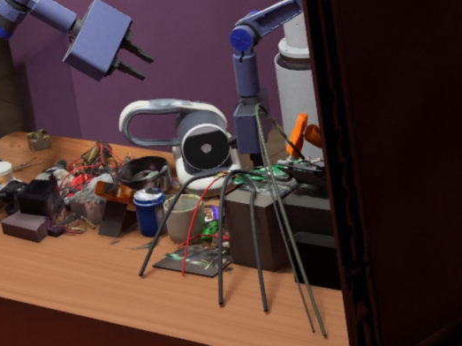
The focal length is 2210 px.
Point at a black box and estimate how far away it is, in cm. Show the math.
Pixel: (45, 207)
Edges: (0, 222), (60, 196)
Size in the image = √((60 - 0)² + (222 - 196)²) = 65 px
Actual size ≈ 13.7 cm
Depth = focal length × actual size / size in the image = 2210 × 13.7 / 65 = 465.8 cm
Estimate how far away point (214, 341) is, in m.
4.062
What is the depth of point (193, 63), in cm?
622.0
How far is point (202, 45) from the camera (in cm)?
622.8
